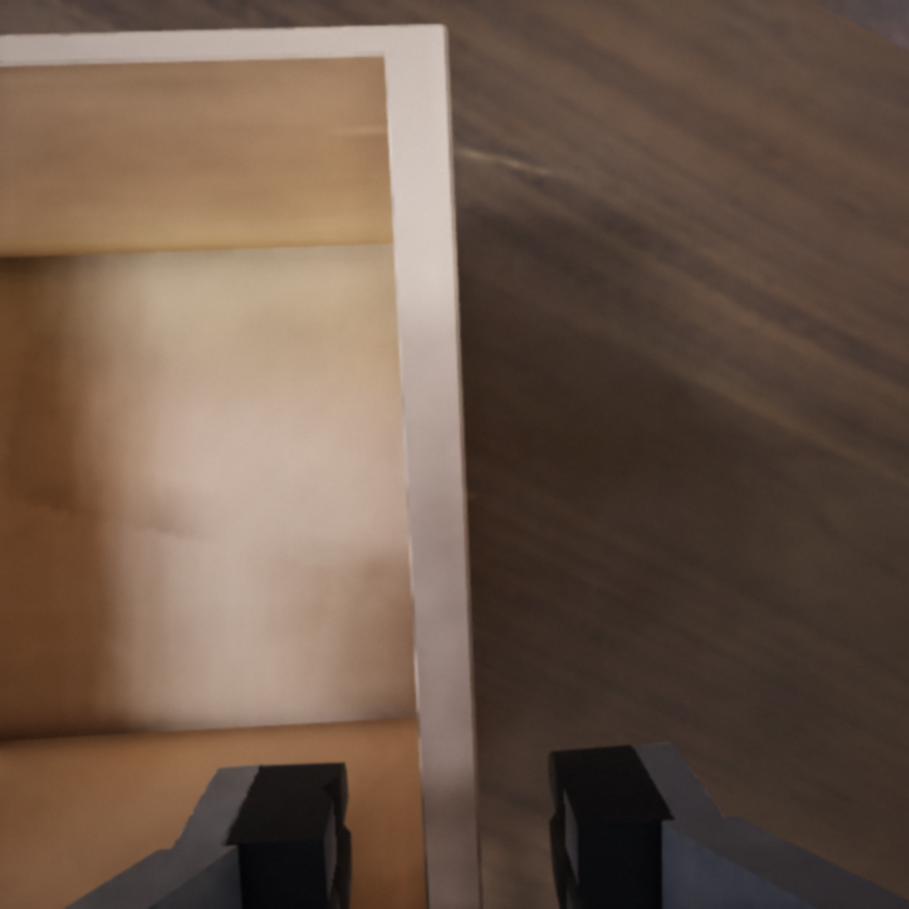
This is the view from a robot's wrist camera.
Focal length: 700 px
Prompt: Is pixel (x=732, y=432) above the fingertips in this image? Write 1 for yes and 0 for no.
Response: 1.

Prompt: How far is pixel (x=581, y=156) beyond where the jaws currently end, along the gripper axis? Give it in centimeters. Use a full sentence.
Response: The forward offset of pixel (x=581, y=156) from the gripper's fingertips along the tool axis is 7.0 centimeters.

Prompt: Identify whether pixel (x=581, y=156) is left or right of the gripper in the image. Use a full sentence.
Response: Pixel (x=581, y=156) lies to the gripper's right.

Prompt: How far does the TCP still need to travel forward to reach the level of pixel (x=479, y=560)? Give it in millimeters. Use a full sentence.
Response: The fingertips would come level with pixel (x=479, y=560) after a forward move of 71 millimeters.

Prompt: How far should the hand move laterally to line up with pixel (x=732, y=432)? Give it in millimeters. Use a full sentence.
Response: Measured sideways from the fingers, the position of pixel (x=732, y=432) is 65 millimeters right.

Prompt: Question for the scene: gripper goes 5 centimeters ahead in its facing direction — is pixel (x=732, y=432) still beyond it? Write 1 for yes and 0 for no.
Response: 1

